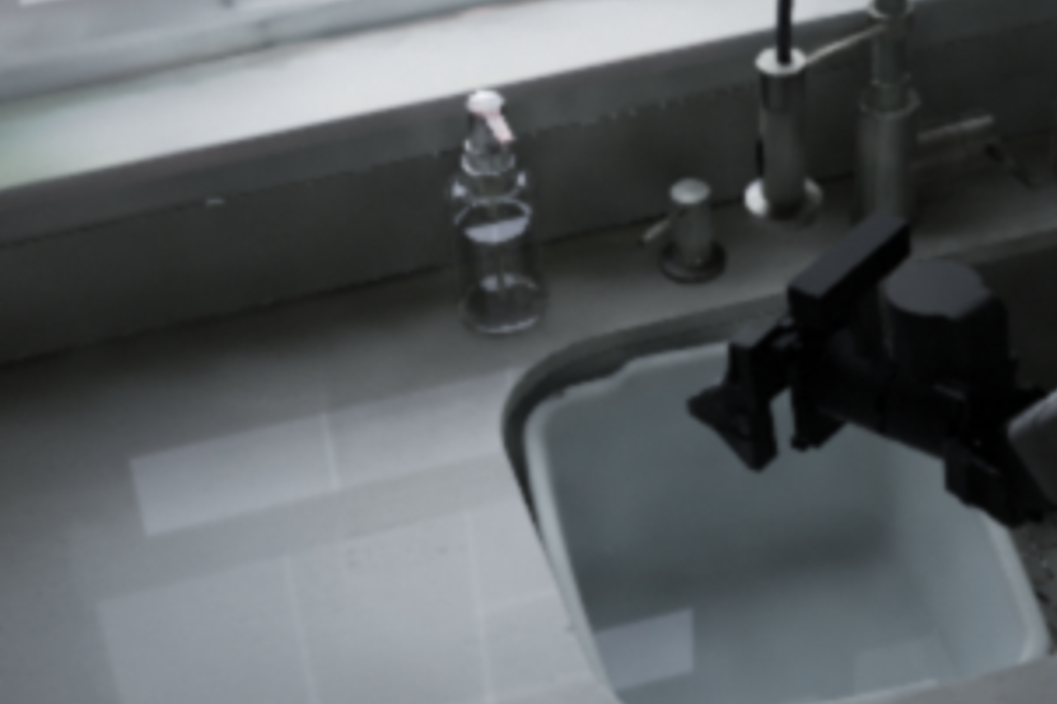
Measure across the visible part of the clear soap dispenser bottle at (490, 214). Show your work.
Actual size ≈ 7.0 cm
Endpoints: (444, 219), (538, 209)
Size in pixels = sqrt((538 - 444)^2 + (219 - 209)^2) = 95 px
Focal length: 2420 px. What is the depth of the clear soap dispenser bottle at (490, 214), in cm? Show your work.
Depth = focal length * actual size / size in pixels = 2420 * 7.0 / 95 = 178.3 cm
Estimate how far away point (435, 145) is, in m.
1.829
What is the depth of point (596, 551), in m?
1.905
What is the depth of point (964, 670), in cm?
178.4
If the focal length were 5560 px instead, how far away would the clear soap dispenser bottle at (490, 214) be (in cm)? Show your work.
Depth = focal length * actual size / size in pixels = 5560 * 7.0 / 95 = 409.7 cm
